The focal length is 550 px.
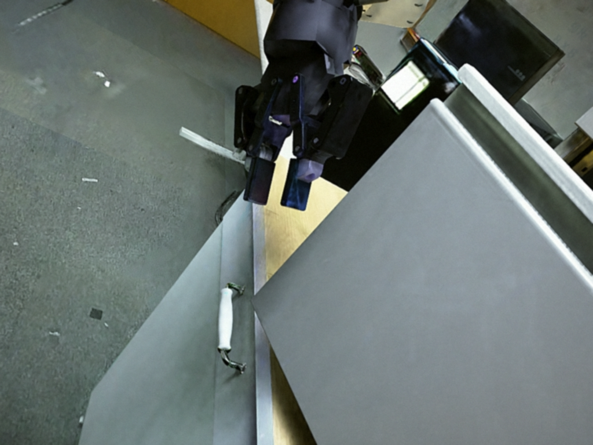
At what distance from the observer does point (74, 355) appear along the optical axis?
1445mm

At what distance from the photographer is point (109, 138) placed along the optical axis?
2166 millimetres

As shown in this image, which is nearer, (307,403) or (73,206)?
(307,403)

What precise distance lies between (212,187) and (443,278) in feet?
6.66

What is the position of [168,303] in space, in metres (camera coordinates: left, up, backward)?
(0.245, -0.155, -1.051)

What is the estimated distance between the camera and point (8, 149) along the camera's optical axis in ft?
5.92

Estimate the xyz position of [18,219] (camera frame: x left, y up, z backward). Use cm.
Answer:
(83.0, 0.8, -163.6)

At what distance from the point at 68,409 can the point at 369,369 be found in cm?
113.8

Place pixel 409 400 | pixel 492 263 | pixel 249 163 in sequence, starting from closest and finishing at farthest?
pixel 492 263, pixel 409 400, pixel 249 163

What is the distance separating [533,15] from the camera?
1.92 m

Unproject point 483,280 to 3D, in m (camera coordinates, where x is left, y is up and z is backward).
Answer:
(-0.130, -0.041, -0.381)

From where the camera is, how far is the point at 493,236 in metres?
0.38

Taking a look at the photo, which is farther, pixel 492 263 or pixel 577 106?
pixel 577 106

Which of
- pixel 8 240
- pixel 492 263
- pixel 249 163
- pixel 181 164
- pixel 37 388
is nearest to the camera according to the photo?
pixel 492 263

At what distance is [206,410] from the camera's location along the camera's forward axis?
71.0 centimetres

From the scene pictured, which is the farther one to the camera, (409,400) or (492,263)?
(409,400)

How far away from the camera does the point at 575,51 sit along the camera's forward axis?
169.6 centimetres

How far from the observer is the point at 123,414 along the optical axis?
1.00 m

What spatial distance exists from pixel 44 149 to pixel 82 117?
297 millimetres

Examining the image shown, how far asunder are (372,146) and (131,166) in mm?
1254

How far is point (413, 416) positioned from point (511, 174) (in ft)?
0.63

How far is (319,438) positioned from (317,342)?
0.08 metres

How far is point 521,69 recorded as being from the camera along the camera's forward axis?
1040 mm
